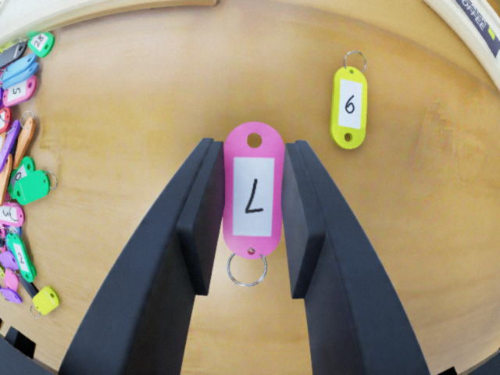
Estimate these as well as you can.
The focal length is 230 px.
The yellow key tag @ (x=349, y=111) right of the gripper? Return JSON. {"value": true}
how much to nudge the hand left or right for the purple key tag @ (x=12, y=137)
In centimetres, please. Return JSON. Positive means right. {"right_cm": -19.7}
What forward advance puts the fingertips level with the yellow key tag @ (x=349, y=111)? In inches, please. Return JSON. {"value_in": 2.2}
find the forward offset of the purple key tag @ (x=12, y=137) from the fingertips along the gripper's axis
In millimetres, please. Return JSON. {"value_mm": 43}
